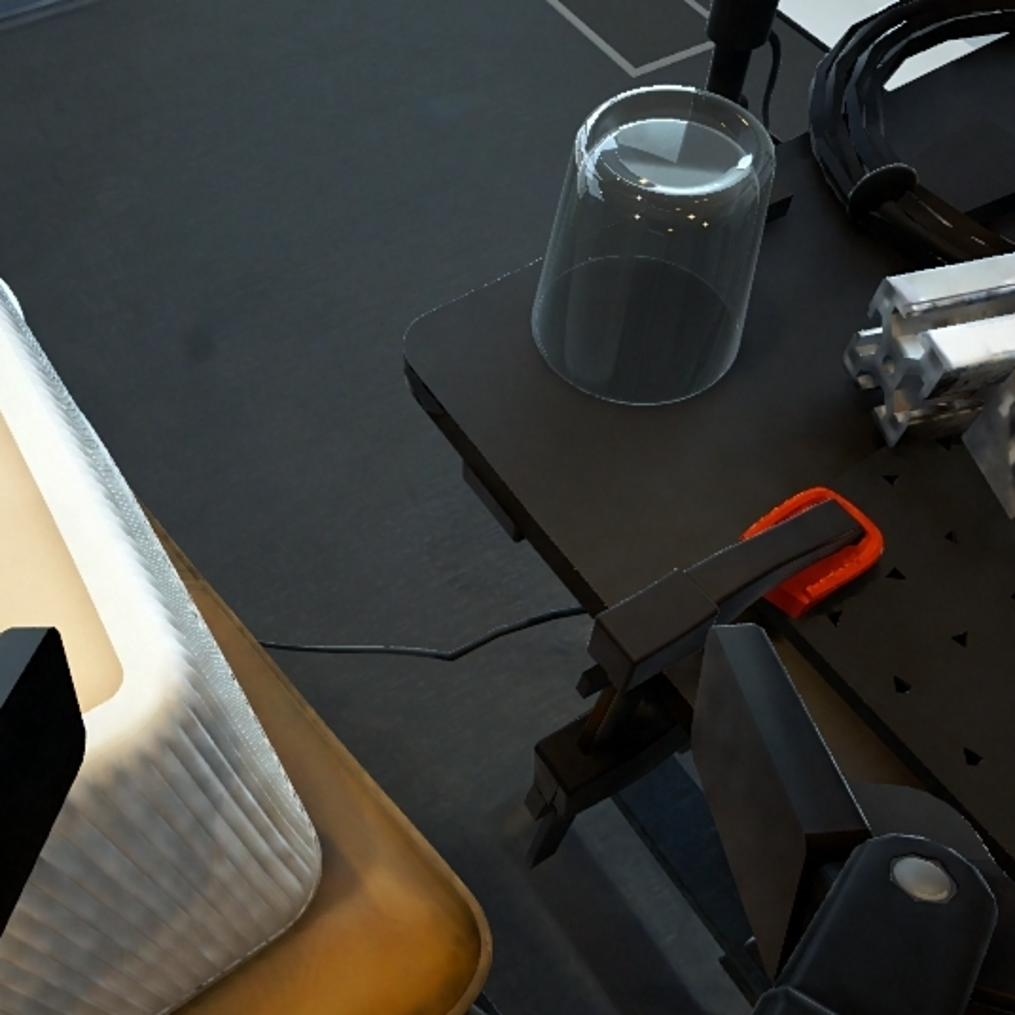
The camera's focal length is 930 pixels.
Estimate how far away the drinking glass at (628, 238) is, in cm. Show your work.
Actual size: about 6.6 cm
Edges: (554, 220), (755, 270)
Size in the image = sqrt((755 - 554)^2 + (270 - 220)^2) = 207 px
Depth = focal length * actual size / size in the image = 930 * 6.6 / 207 = 29.7 cm
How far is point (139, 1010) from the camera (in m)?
0.298
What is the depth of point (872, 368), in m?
0.308
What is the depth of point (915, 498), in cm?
29.8
